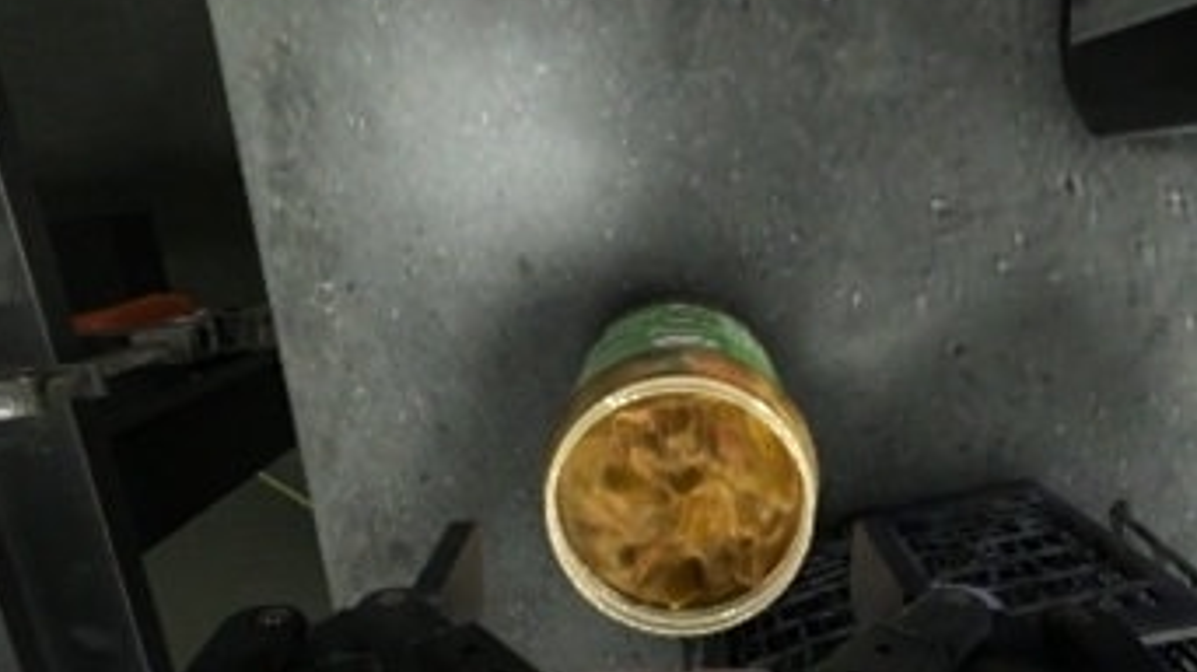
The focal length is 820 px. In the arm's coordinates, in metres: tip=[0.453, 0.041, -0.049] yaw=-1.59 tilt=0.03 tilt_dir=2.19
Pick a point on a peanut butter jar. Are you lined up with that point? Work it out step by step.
Peanut butter jar: at (691, 425)
Where the gripper would land: (667, 509)
Offset right in the picture ≈ 0.007 m
Offset up in the picture ≈ 0.024 m
Picture right, in the arm's axes = (cos(yaw), sin(yaw)) = (cos(-1.59), sin(-1.59)) = (-0.019, -1.000)
Picture up, in the arm's axes = (-sin(yaw), cos(yaw)) = (1.000, -0.019)
Move = offset right · picture right + offset up · picture up = 0.007 · (-0.019, -1.000) + 0.024 · (1.000, -0.019) = (0.024, -0.007) m
Goal = tip + move = (0.453, 0.041) + (0.024, -0.007) = (0.477, 0.034) m
Length of the move = √(0.024² + (-0.007)²) = 0.025 m
Lined up (within 0.02 m)? 0.025 ≥ 0.02, so no
